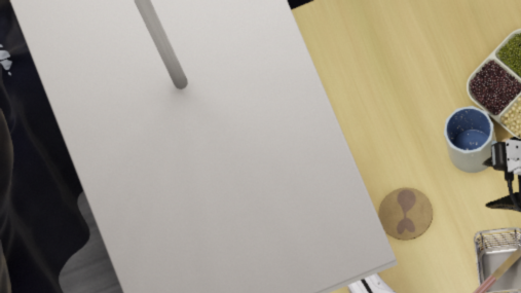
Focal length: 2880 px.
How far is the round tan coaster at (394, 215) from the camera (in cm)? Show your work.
True size ~ 9.1 cm
Opposite edges: (394, 190), (417, 237)
Apparent size = sqrt((417 - 394)**2 + (237 - 190)**2) = 52 px
Distance from the camera = focal length * true size / apparent size = 2880 * 9.1 / 52 = 504.0 cm
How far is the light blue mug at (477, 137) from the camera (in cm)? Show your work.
True size ~ 8.1 cm
Opposite edges: (446, 144), (495, 134)
Apparent size = sqrt((495 - 446)**2 + (144 - 134)**2) = 50 px
Distance from the camera = focal length * true size / apparent size = 2880 * 8.1 / 50 = 466.6 cm
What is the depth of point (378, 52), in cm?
488.2
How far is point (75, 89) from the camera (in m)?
3.273
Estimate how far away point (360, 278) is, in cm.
318.5
